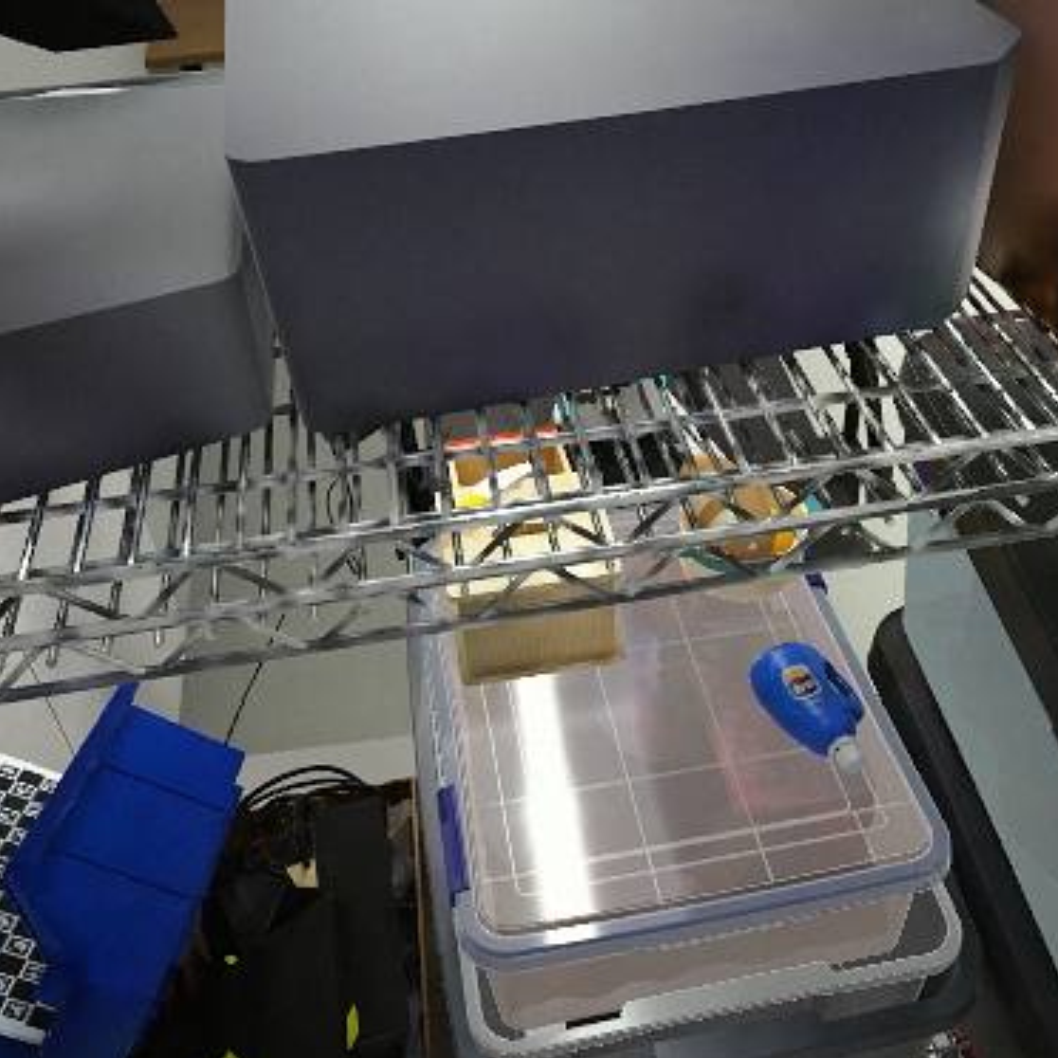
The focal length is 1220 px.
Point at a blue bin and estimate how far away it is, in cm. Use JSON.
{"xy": [118, 911], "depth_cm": 87.7}
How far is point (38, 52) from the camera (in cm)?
224.2
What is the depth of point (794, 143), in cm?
48.5
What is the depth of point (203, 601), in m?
2.722
